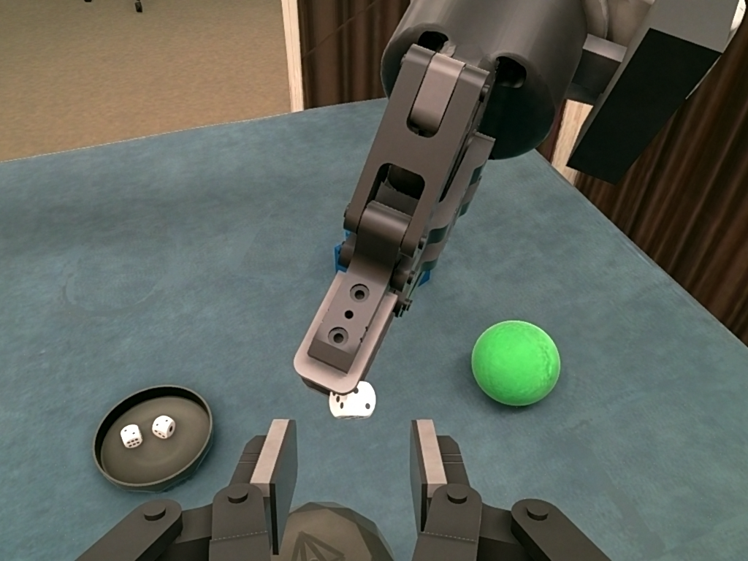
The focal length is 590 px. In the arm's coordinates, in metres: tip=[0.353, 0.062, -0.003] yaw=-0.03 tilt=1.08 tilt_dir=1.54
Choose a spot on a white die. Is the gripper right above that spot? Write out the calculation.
White die: at (341, 407)
Spot straight below the gripper: below the picture
Gap right in the picture ≈ -0.003 m
Gap up in the picture ≈ 0.016 m
Picture right, in the arm's axes = (cos(yaw), sin(yaw)) = (cos(-0.03), sin(-0.03)) = (1.000, -0.030)
Picture up, in the arm's axes = (-sin(yaw), cos(yaw)) = (0.030, 1.000)
Move = gap right · picture right + gap up · picture up = -0.003 · (1.000, -0.030) + 0.016 · (0.030, 1.000) = (-0.003, 0.016) m
New position = tip + move = (0.353, 0.062) + (-0.003, 0.016) = (0.350, 0.078) m
Length of the move = √((-0.003)² + 0.016²) = 0.016 m
Lined up (within 0.02 m)? 0.016 < 0.02, so yes
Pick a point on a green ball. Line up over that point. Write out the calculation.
Green ball: at (527, 375)
Spot straight below the gripper: below the picture
Gap right in the picture ≈ 0.116 m
Gap up in the picture ≈ 0.163 m
Picture right, in the arm's axes = (cos(yaw), sin(yaw)) = (cos(-0.03), sin(-0.03)) = (1.000, -0.030)
Picture up, in the arm's axes = (-sin(yaw), cos(yaw)) = (0.030, 1.000)
Move = gap right · picture right + gap up · picture up = 0.116 · (1.000, -0.030) + 0.163 · (0.030, 1.000) = (0.121, 0.160) m
New position = tip + move = (0.353, 0.062) + (0.121, 0.160) = (0.474, 0.222) m
Length of the move = √(0.121² + 0.160²) = 0.201 m
Lined up before the move (within 0.02 m)? 0.201 ≥ 0.02, so no
